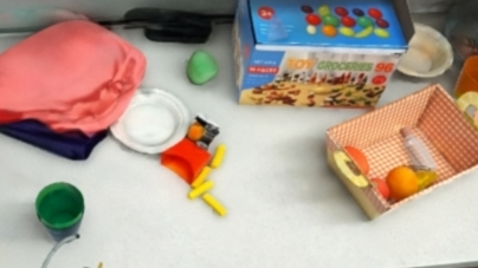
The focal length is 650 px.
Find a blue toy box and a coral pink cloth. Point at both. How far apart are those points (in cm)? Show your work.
Blue toy box: at (336, 50), depth ≈ 118.8 cm
Coral pink cloth: at (33, 76), depth ≈ 126.5 cm
Gap in the image plane ≈ 56.4 cm
Depth gap = 126.5 - 118.8 = 7.7 cm
Straight-line distance = √(gap in the image plane² + depth gap²) = √(56.4² + 7.7²) = 56.9 cm
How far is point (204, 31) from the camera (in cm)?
140.0
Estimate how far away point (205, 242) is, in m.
1.153
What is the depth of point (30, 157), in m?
1.228
